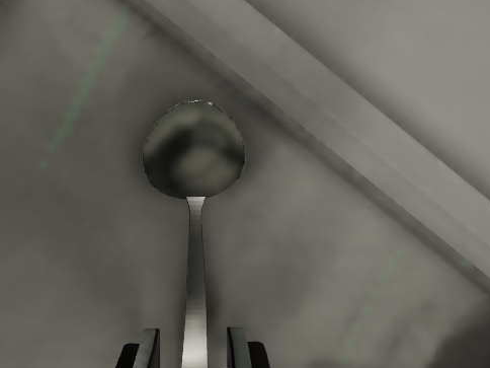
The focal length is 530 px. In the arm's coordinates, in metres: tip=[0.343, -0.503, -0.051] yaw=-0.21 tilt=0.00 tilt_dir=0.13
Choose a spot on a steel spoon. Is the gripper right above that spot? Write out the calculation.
Steel spoon: at (183, 151)
Going straight down, the gripper lands at: (194, 333)
Error right in the image ≈ -0.004 m
Error up in the image ≈ 0.075 m
Image right, in the arm's axes = (cos(yaw), sin(yaw)) = (cos(-0.21), sin(-0.21)) = (0.978, -0.208)
Image up, in the arm's axes = (-sin(yaw), cos(yaw)) = (0.208, 0.978)
Move = error right × image right + error up × image up = -0.004 × (0.978, -0.208) + 0.075 × (0.208, 0.978) = (0.012, 0.074) m
Target = tip + move = (0.343, -0.503) + (0.012, 0.074) = (0.355, -0.429) m
Distance to move = √(0.012² + 0.074²) = 0.075 m
Lined up (within 0.02 m)? 0.075 ≥ 0.02, so no
